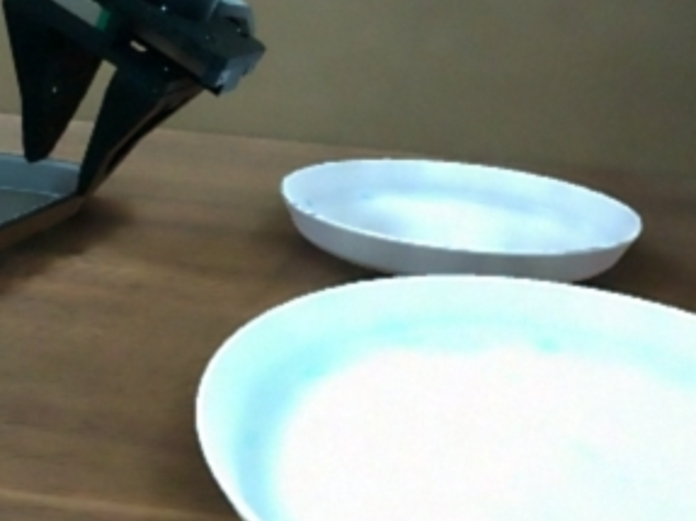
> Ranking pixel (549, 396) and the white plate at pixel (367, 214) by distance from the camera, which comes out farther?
The white plate at pixel (367, 214) lies farther out.
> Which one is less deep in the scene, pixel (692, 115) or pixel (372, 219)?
Going with pixel (372, 219).
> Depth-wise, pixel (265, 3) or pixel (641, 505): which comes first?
Pixel (641, 505) is nearer the lens.
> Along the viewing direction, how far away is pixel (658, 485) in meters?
Maybe 0.191 m.
